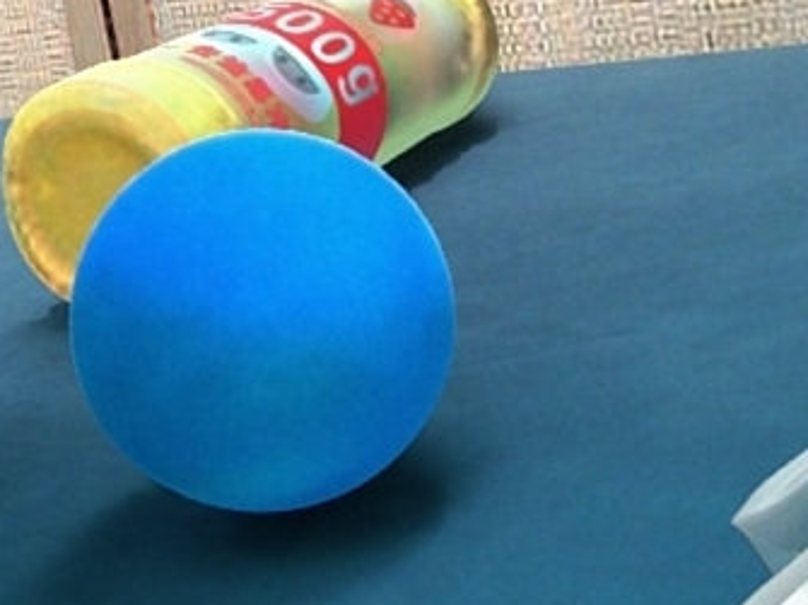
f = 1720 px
Would the blue ball @ (309, 309) go between two walls 3cm apart? Answer yes or no.
no
Estimate the camera's range to the blue ball @ (309, 309). Use centimeters.
Looks like 25.6cm.
